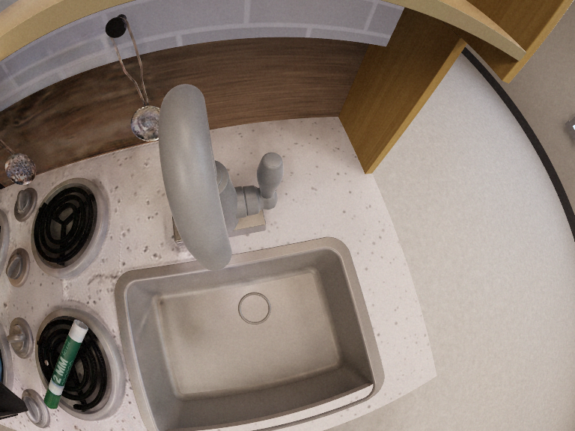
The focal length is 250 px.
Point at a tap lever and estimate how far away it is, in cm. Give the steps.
Pixel: (267, 163)
Edges: (256, 175), (283, 175)
Span in the image = 283 − 256 = 27 px
True span ≈ 2.1 cm
Depth = focal length × true span ÷ span in the image = 250 × 2.1 ÷ 27 = 19.4 cm
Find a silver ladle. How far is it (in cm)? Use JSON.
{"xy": [149, 124], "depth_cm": 22.0}
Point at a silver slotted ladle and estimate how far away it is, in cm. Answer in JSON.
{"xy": [14, 176], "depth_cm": 17.8}
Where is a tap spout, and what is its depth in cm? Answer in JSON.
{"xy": [203, 200], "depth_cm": 8.1}
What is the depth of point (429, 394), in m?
0.73
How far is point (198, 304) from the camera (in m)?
0.29
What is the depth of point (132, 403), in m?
0.17
